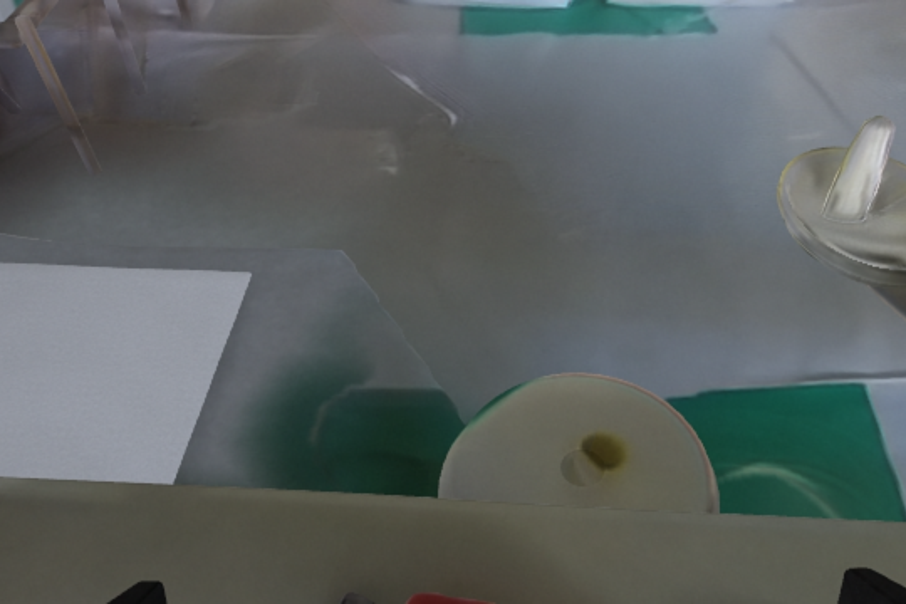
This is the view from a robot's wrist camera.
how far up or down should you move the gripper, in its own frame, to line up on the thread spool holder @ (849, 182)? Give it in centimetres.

4.2 cm down

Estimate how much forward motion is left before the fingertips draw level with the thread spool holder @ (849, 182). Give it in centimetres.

approximately 37.3 cm

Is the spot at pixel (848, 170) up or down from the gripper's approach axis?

down

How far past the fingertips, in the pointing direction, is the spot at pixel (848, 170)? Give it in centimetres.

approximately 37.4 cm

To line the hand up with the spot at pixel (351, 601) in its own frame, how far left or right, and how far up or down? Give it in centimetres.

5.8 cm to the left; 20.2 cm down

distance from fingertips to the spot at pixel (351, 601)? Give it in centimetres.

approximately 30.0 cm

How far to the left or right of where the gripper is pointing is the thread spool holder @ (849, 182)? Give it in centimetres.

21.5 cm to the right

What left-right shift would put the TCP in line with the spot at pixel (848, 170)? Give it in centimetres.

21.3 cm to the right

